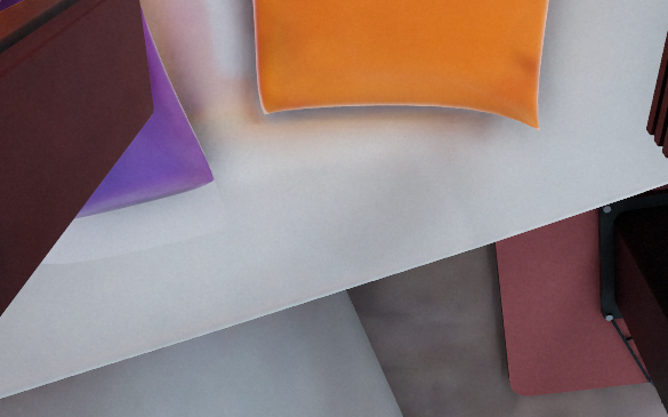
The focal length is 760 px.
1. Tell me which of the spot at pixel <282, 45> and the spot at pixel <94, 53> sits nearer to the lens. Use a full sentence.
Out of the spot at pixel <282, 45> and the spot at pixel <94, 53>, closest to the camera is the spot at pixel <94, 53>.
2. Need to know the nearer one: the spot at pixel <463, 313> or the spot at pixel <111, 45>. Use a full sentence.
When the spot at pixel <463, 313> and the spot at pixel <111, 45> are compared by distance to the camera, the closer is the spot at pixel <111, 45>.
3. Let me check the distance from the spot at pixel <463, 313> to the spot at pixel <111, 45>. I need it in inches. Roughly is fine. Use a full sentence.
The estimated distance from the spot at pixel <111, 45> to the spot at pixel <463, 313> is 42 inches.
4. depth of the spot at pixel <471, 360>
I need it in inches. Roughly is fine. Use a full sentence.
The distance from the camera to the spot at pixel <471, 360> is 46 inches.
5. What's the distance from my viewpoint to the spot at pixel <474, 369>? I need it in inches. Roughly is fine. Use a full sentence.
The camera's distance to the spot at pixel <474, 369> comes out to 46 inches.
6. Give me the depth of the spot at pixel <653, 191>. I need it in inches. Roughly is fine. Use a full sentence.
The camera sees the spot at pixel <653, 191> at a depth of 39 inches.
7. distance from the spot at pixel <474, 369> to the spot at pixel <282, 45>? I need it in inches. Roughly is fine. Use a full sentence.
The straight-line distance between the spot at pixel <474, 369> and the spot at pixel <282, 45> is 43 inches.
